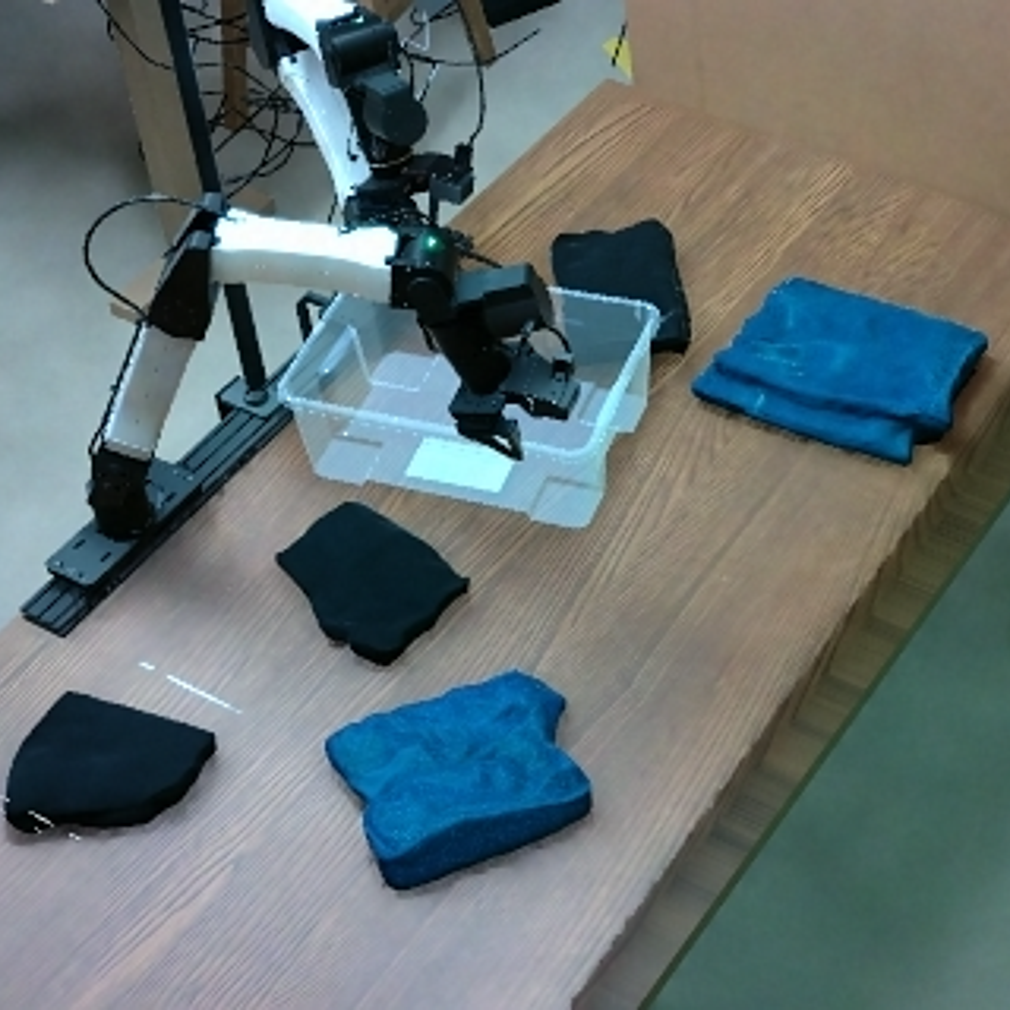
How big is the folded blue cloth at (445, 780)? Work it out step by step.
True size ≈ 21.2 cm
Opposite edges: (363, 812), (555, 739)
Apparent size = sqrt((555 - 363)^2 + (812 - 739)^2) = 205 px
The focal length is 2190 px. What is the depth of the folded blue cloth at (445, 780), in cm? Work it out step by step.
Depth = focal length * true size / apparent size = 2190 * 21.2 / 205 = 226.5 cm
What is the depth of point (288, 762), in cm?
228.8
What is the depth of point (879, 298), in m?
2.79
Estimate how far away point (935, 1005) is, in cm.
292.4
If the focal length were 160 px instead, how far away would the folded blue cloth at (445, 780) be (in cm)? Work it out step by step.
Depth = focal length * true size / apparent size = 160 * 21.2 / 205 = 16.5 cm
